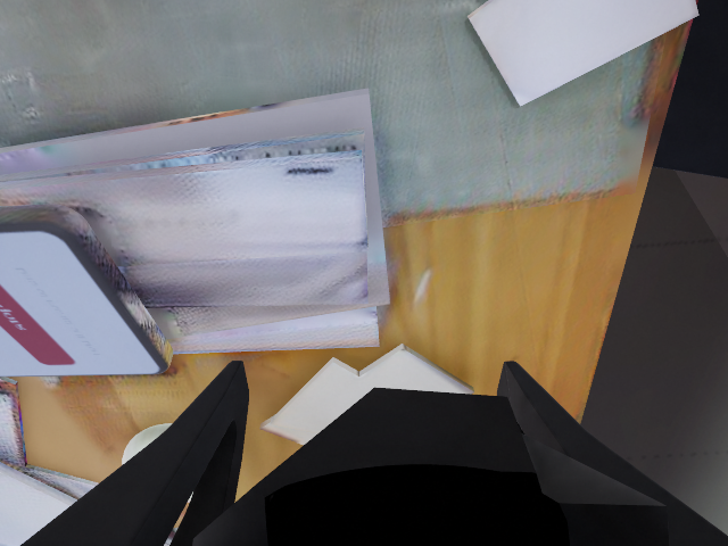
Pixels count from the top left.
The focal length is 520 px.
From the camera's point of view, which is nearer: the point at (x=663, y=502) or the point at (x=308, y=267)?
a) the point at (x=663, y=502)
b) the point at (x=308, y=267)
=> a)
Which one's further back, the point at (x=360, y=157) or the point at (x=39, y=535)?
a) the point at (x=39, y=535)
b) the point at (x=360, y=157)
=> b)
Determine the distance from the point at (x=256, y=269) to the point at (x=308, y=267).
a) 0.028 meters
b) 0.016 meters
c) 0.050 meters
=> b)
How far apart are the point at (x=39, y=535) and the point at (x=698, y=98) in real space, point to point?
a) 0.755 meters
b) 1.623 meters
=> a)
Estimate, in the real 3D scene, the distance from the point at (x=232, y=52) to the point at (x=663, y=502).
a) 0.066 meters
b) 0.138 meters
c) 0.600 meters
d) 0.287 meters
=> b)
What is the distance between the camera and the point at (x=256, y=269)?
a) 0.352 meters
b) 0.524 meters
c) 0.159 meters
d) 0.237 meters
=> c)
Camera distance of the point at (x=698, y=98)?
a) 2.315 meters
b) 0.625 meters
c) 0.325 meters
d) 1.203 meters
=> b)
How far off is the point at (x=232, y=52) from whoever took this picture?
a) 0.351 meters
b) 0.137 meters
c) 0.560 meters
d) 0.219 meters
=> b)
